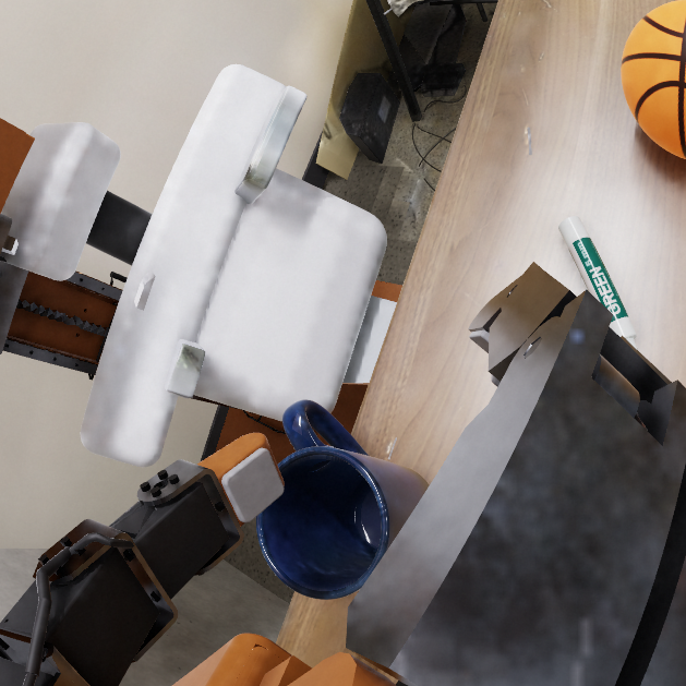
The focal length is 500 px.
[request] Is the point at <392, 219> at a shallower depth than the point at <300, 229>?
(1) Yes
(2) No
[reply] 2
[request] Less than 0.16 m from the camera: is that where the point at <608, 297> is?
(1) No
(2) Yes
[reply] 1
[request] What distance is there between the point at <216, 442> and the point at <453, 453>?
(1) 0.564 m
(2) 0.922 m
(3) 1.509 m
[reply] 3
[request] Which of the point at <453, 453> and the point at <216, 442> is at the front, depth-wise?
(1) the point at <216, 442>
(2) the point at <453, 453>
[reply] 2
[request] If I'm looking through this camera, how far away is the point at <143, 604>?
(1) 0.142 m
(2) 0.099 m
[reply] 1
